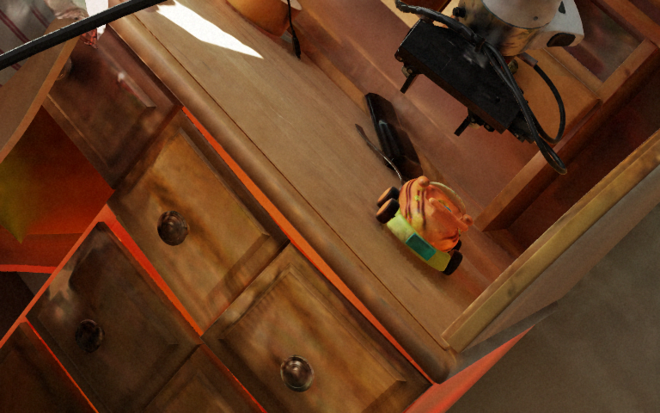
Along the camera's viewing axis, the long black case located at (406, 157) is 112.0 centimetres out.
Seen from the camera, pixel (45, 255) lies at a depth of 106.9 centimetres.
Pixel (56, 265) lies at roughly 106.4 centimetres from the camera.
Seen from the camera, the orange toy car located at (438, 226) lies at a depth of 87.0 centimetres.
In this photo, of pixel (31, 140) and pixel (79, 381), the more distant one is pixel (31, 140).
